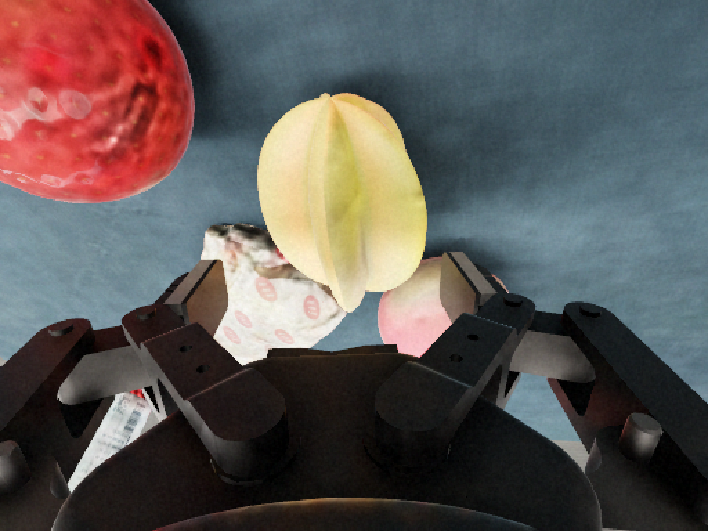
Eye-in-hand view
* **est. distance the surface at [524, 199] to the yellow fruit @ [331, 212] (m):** 0.11
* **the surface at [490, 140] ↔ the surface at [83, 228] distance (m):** 0.24
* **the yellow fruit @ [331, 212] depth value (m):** 0.12
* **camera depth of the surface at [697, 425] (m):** 0.07
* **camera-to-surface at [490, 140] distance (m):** 0.16
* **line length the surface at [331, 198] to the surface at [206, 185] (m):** 0.11
